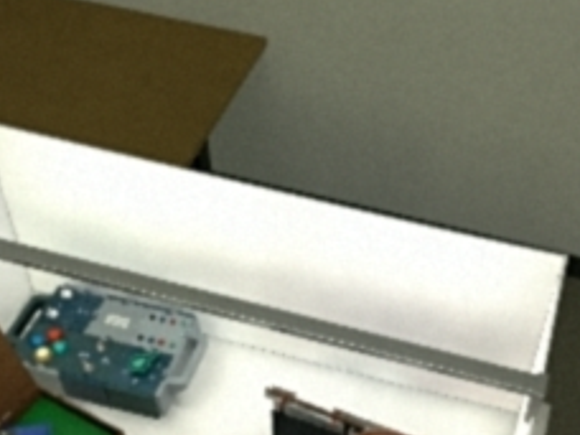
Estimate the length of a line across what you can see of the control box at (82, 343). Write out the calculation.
Real span: about 40.3 cm
Opposite edges: (10, 326), (195, 372)
Span in the image = sqrt((195 - 10)^2 + (372 - 326)^2) = 191 px
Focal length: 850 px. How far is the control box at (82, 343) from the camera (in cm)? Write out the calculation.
Distance from the camera = focal length * real span / span in the image = 850 * 40.3 / 191 = 179.3 cm
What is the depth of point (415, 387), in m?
1.791
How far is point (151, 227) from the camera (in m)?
1.648
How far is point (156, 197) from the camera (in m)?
1.581
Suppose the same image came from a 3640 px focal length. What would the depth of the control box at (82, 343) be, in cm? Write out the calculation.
Distance from the camera = focal length * real span / span in the image = 3640 * 40.3 / 191 = 768.0 cm
